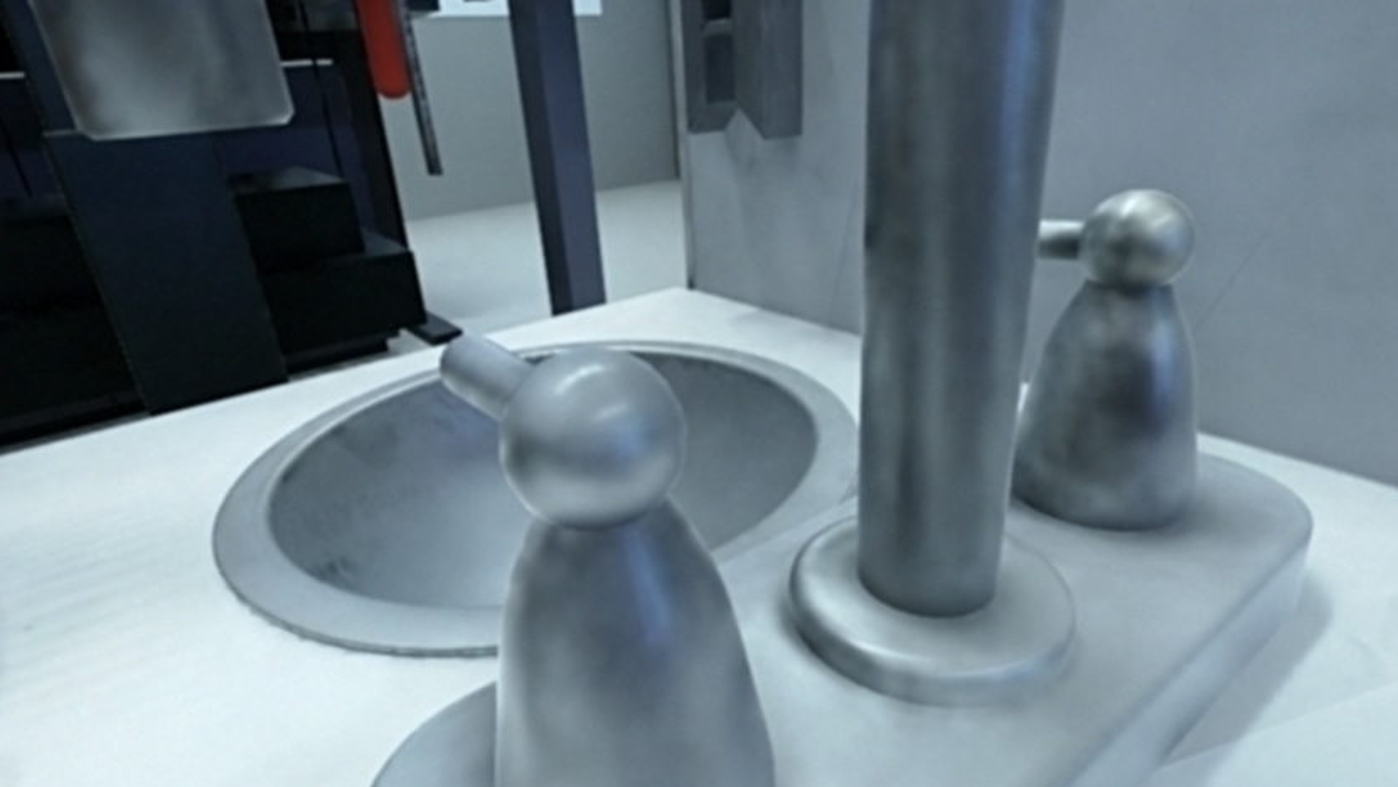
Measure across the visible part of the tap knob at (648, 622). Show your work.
Real size ≈ 2.2 cm
Edges: (498, 642), (734, 611)
Apparent size = √((734 - 498)² + (642 - 611)²) = 238 px
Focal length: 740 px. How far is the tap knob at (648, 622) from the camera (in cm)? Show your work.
Distance = focal length × real size / apparent size = 740 × 2.2 / 238 = 6.8 cm
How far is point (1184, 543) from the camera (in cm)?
11.8
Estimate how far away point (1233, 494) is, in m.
0.13
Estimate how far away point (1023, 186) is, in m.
0.08
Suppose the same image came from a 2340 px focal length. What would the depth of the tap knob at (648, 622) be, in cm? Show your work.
Distance = focal length × real size / apparent size = 2340 × 2.2 / 238 = 21.6 cm
